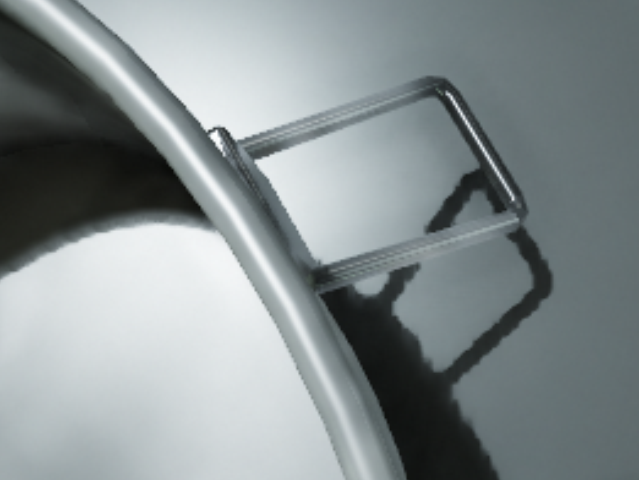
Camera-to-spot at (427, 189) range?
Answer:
128 mm
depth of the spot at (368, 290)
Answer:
126 mm
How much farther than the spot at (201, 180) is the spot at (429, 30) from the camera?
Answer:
68 mm
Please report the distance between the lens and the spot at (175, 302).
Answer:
126 mm
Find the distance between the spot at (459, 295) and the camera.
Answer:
123 mm
